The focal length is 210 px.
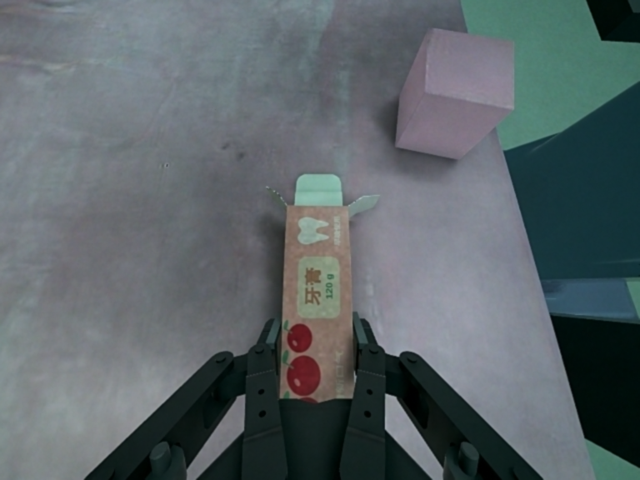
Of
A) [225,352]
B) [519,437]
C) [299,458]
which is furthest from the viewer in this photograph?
[519,437]

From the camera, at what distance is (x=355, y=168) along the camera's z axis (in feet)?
0.688

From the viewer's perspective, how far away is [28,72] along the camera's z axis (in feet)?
0.769

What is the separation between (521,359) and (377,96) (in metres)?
0.287

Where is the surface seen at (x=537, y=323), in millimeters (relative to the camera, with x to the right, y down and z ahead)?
(186, 72, 176)

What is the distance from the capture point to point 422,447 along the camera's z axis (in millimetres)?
153

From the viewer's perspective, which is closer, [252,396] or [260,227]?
[252,396]

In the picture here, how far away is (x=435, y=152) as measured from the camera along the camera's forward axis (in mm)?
210

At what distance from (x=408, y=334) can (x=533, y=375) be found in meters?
0.103

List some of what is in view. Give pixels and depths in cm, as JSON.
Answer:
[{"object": "pink cube block", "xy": [442, 90], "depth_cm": 15.7}, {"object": "toothpaste box", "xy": [308, 340], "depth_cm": 13.0}]

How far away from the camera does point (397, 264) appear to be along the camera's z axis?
0.611ft

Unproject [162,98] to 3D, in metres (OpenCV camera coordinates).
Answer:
(-0.175, -0.157, 0.228)

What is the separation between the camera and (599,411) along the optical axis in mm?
237

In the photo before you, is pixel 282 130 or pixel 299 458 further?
pixel 282 130

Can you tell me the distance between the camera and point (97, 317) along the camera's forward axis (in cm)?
17.2

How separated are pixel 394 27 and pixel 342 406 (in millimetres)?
391

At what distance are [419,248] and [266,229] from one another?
144mm

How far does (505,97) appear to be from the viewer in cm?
15.6
